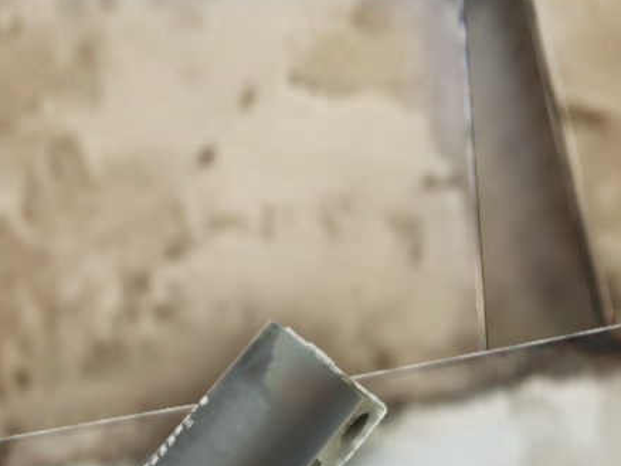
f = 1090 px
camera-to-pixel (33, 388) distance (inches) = 13.0
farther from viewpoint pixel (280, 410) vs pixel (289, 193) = pixel (289, 193)
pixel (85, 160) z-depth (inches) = 13.4
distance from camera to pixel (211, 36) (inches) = 13.6
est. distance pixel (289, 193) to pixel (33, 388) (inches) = 3.8
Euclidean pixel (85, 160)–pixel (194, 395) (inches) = 3.2
